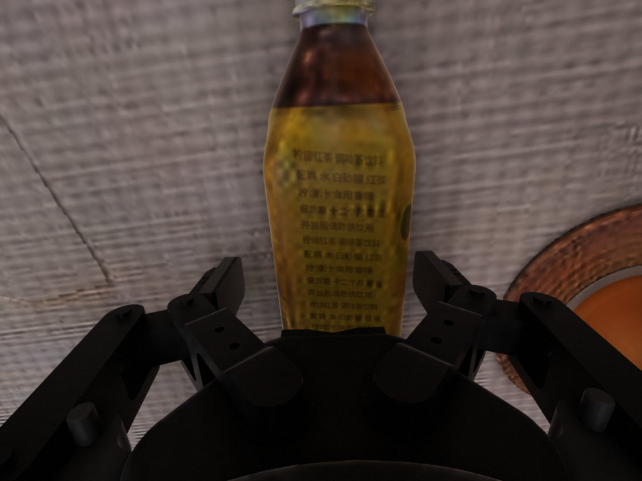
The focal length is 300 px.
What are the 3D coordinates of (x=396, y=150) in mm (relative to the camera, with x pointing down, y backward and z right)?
(-31, -102, 26)

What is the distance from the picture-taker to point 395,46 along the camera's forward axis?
0.138 meters

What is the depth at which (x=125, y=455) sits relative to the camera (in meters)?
0.062

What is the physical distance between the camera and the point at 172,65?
5.55 inches

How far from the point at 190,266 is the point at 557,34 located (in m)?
0.224

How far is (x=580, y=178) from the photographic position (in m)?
0.163

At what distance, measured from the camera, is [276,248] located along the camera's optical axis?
12.0 cm

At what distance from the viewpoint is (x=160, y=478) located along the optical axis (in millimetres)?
52

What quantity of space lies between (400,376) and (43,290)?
238 mm

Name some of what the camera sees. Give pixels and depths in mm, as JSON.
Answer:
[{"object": "drink bottle", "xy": [349, 191], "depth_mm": 107}]

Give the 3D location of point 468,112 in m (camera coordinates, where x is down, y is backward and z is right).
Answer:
(-0.064, -0.149, 0.074)

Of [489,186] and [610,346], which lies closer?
[610,346]

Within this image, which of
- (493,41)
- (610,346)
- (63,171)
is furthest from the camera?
(63,171)

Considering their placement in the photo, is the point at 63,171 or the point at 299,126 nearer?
the point at 299,126

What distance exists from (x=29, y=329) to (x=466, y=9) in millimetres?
322

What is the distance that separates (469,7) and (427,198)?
0.087 meters

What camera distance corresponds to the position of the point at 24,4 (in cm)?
13.1

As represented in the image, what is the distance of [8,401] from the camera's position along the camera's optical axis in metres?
0.239
